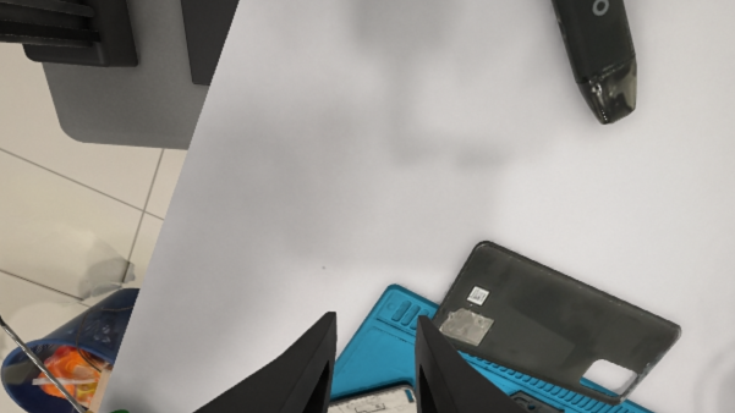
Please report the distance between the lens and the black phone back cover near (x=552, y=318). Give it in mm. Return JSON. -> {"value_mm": 200}
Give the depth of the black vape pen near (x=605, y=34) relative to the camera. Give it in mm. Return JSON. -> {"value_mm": 137}
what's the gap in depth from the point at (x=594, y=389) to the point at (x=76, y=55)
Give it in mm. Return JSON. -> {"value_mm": 401}
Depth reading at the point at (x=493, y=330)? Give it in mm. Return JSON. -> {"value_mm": 204}
